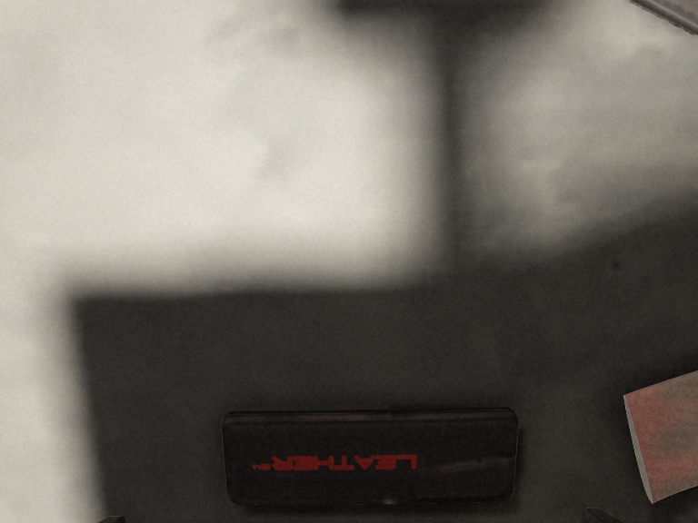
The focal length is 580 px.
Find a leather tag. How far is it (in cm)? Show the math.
Position in the image: (334, 449)
Endpoints: (223, 459), (516, 454)
Apparent size = sqrt((516 - 223)^2 + (459 - 454)^2) = 293 px
Actual size ≈ 6.6 cm
Distance = focal length * actual size / apparent size = 580 * 6.6 / 293 = 13.1 cm
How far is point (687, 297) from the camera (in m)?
0.124
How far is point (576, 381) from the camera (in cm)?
13.0
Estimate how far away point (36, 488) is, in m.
0.137
